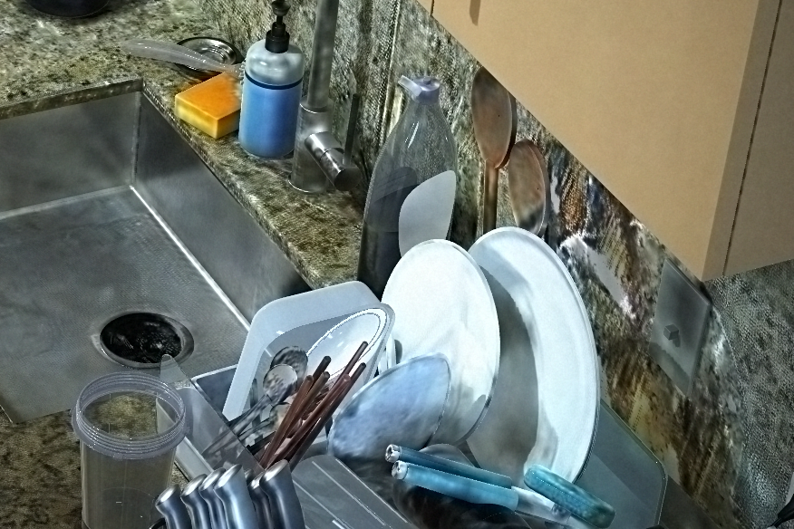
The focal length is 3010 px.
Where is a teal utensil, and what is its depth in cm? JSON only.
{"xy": [429, 472], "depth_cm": 266.0}
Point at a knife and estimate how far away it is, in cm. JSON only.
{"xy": [234, 494], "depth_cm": 240.0}
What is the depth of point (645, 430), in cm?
289.1
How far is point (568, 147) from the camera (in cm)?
233.0
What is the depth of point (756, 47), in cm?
209.2
